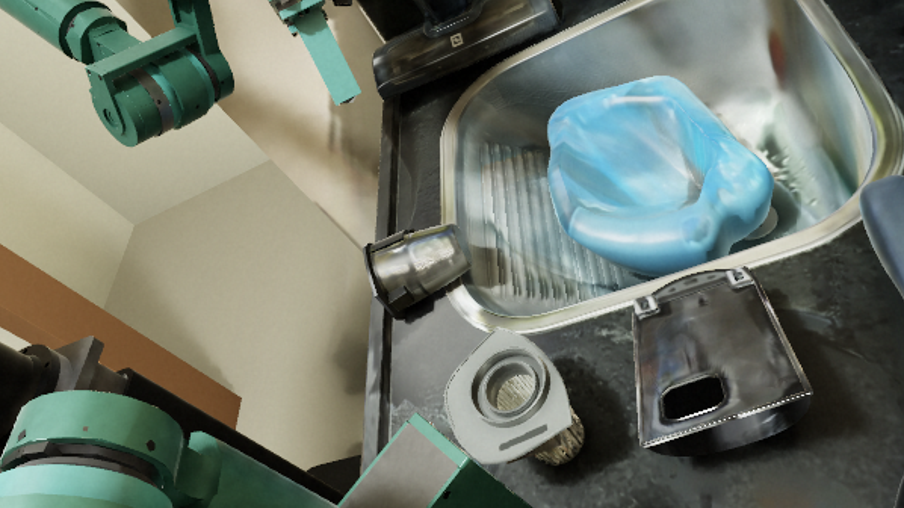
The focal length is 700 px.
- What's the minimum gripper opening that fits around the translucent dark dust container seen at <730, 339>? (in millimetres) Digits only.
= 101
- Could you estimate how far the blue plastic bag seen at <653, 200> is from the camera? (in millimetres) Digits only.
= 816
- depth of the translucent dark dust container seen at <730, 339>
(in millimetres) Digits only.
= 465
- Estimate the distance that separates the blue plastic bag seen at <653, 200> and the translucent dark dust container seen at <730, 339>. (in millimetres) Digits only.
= 377
